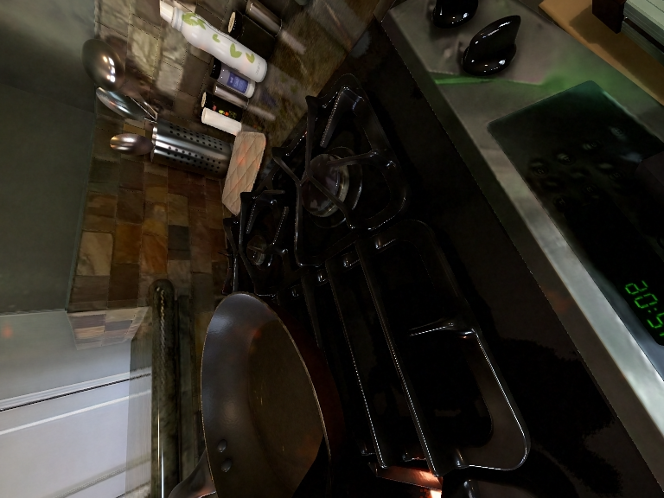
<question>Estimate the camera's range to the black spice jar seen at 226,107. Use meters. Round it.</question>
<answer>0.62</answer>
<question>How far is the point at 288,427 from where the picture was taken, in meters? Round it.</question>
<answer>0.21</answer>
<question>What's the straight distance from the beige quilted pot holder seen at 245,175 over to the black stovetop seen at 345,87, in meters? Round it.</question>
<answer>0.38</answer>
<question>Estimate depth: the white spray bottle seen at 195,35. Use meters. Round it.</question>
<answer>0.46</answer>
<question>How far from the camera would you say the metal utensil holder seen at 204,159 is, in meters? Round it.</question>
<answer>0.66</answer>
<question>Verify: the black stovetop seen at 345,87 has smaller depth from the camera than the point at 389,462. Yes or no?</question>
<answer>no</answer>
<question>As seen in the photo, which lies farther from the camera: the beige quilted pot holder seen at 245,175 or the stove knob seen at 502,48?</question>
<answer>beige quilted pot holder</answer>
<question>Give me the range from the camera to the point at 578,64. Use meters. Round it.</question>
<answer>0.21</answer>
